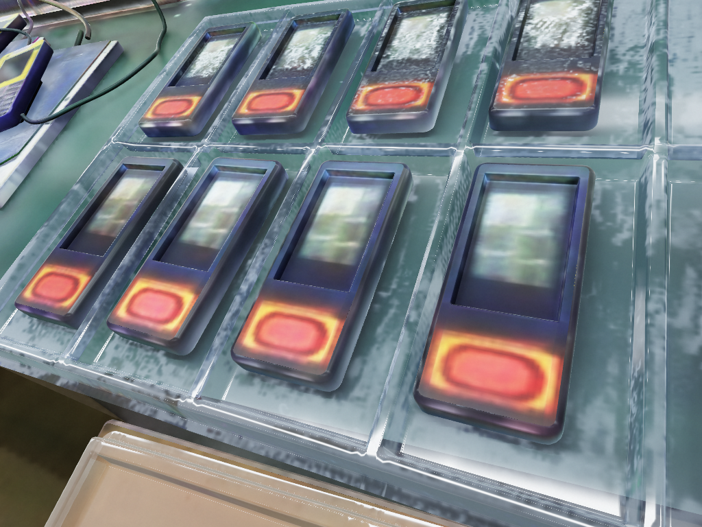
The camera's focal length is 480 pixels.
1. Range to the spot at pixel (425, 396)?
18.0 centimeters or so.
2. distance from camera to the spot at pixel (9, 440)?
The depth is 92.4 centimeters.
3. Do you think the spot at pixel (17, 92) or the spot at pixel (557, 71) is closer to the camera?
the spot at pixel (557, 71)
